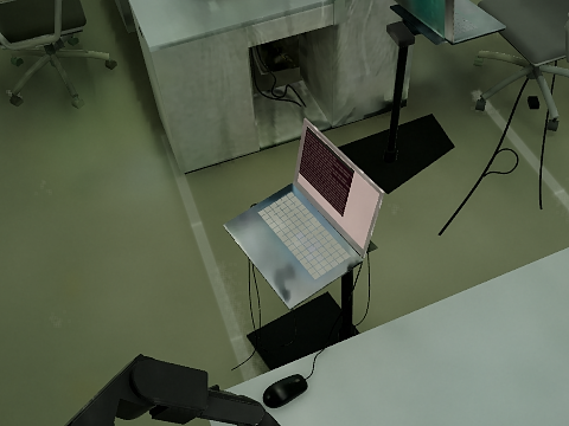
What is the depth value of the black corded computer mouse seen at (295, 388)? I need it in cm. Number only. 162
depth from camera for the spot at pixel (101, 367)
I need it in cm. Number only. 254
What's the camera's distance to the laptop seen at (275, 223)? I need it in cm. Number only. 177
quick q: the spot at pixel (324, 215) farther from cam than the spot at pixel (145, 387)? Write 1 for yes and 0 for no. 1
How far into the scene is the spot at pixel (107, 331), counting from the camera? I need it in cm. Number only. 264
